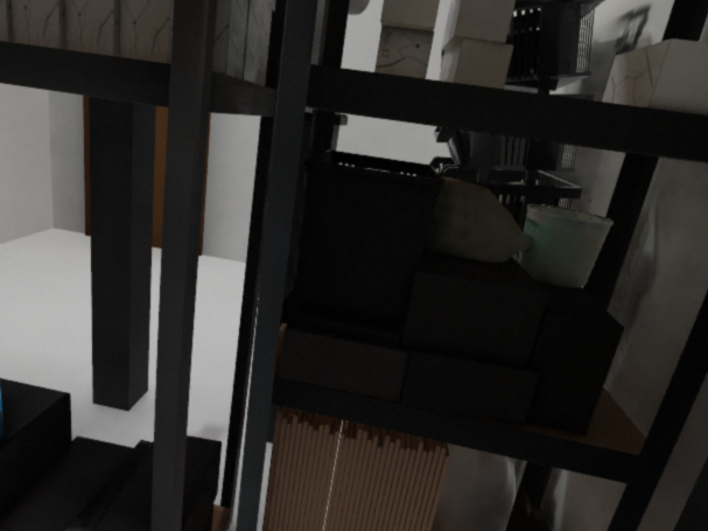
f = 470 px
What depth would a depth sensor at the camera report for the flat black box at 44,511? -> About 89.1 cm from the camera.
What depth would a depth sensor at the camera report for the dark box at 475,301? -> About 68.2 cm from the camera.
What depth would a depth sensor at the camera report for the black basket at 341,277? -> About 70.4 cm from the camera.
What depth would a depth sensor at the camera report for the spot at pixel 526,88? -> About 111.1 cm from the camera.
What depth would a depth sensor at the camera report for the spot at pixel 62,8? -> About 64.3 cm from the camera.
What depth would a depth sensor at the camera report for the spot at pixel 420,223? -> About 66.4 cm from the camera.
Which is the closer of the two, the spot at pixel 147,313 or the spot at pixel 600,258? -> The nearer one is the spot at pixel 600,258.
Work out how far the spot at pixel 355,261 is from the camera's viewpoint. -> I'd estimate 69.4 cm.
